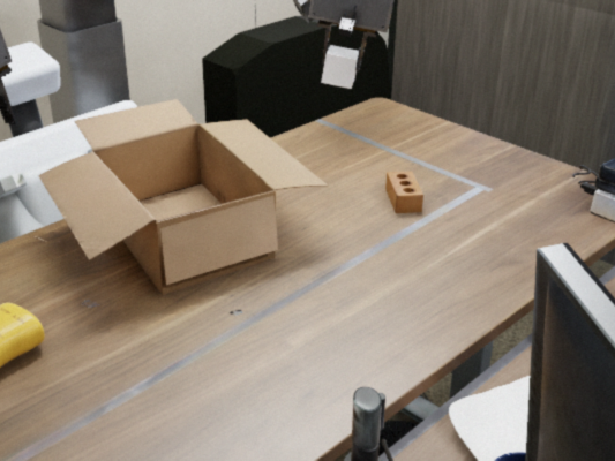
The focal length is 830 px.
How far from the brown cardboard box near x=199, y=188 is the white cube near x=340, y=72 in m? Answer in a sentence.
That's roughly 0.40 metres.

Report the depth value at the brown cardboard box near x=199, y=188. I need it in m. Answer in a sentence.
It's 1.61 metres away.

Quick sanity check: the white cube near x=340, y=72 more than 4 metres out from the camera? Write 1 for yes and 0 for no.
0

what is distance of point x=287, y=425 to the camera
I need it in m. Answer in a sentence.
It's 1.07 metres away.

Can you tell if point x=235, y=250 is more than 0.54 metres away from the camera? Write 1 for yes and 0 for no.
1

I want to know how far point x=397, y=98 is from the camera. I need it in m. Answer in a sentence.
Its depth is about 3.43 metres.

